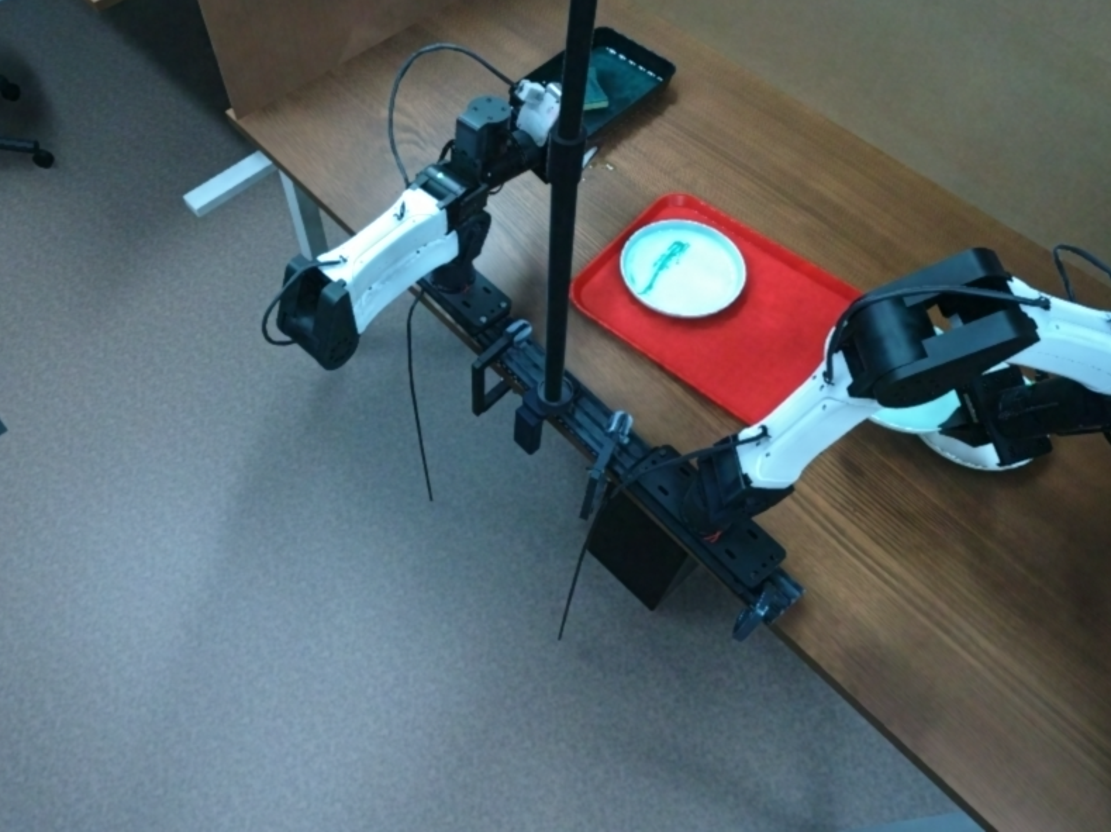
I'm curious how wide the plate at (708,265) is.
0.19 meters
